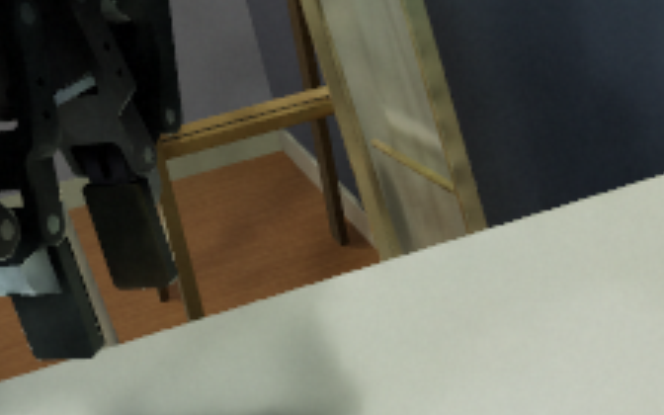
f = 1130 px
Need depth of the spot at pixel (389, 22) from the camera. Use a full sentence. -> The depth of the spot at pixel (389, 22) is 1113 millimetres.
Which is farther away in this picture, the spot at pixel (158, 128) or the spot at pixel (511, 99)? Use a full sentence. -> Of the spot at pixel (158, 128) and the spot at pixel (511, 99), the camera is farther from the spot at pixel (511, 99).
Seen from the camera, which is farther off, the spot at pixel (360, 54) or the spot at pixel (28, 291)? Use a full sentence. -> When the spot at pixel (360, 54) and the spot at pixel (28, 291) are compared by camera distance, the farther is the spot at pixel (360, 54).
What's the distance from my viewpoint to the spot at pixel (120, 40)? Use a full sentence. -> By my estimate, the spot at pixel (120, 40) is 396 millimetres from the camera.
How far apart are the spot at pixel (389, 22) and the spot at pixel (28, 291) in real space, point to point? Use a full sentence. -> The vector from the spot at pixel (389, 22) to the spot at pixel (28, 291) has a length of 823 millimetres.
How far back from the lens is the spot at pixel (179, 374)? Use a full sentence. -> From where the picture was taken, the spot at pixel (179, 374) is about 445 millimetres away.
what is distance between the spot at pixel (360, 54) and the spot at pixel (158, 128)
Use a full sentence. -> The vector from the spot at pixel (360, 54) to the spot at pixel (158, 128) has a length of 934 millimetres.
